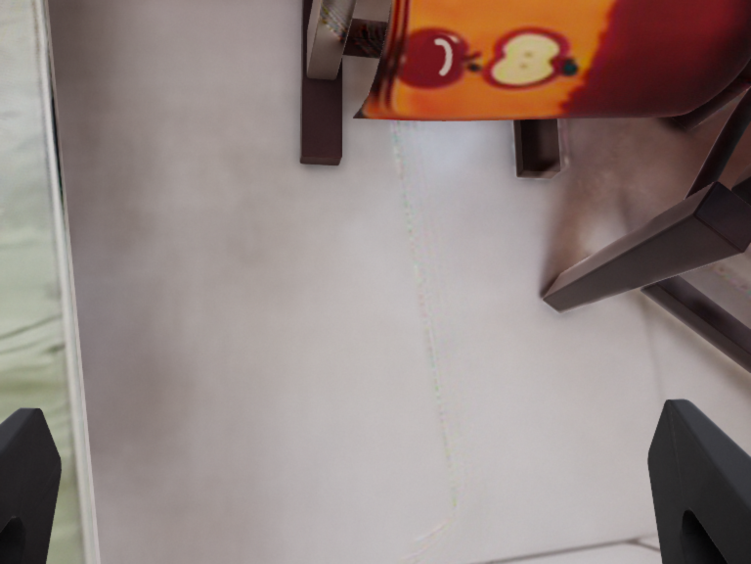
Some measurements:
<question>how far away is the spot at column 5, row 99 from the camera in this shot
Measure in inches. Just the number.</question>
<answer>18.6</answer>
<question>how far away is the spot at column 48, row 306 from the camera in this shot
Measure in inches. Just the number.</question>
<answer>17.8</answer>
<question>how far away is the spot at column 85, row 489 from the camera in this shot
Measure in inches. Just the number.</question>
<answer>17.2</answer>
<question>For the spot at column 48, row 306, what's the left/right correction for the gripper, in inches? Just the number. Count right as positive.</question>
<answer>-6.6</answer>
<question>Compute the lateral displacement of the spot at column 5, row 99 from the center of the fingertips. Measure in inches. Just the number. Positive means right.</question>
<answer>-7.8</answer>
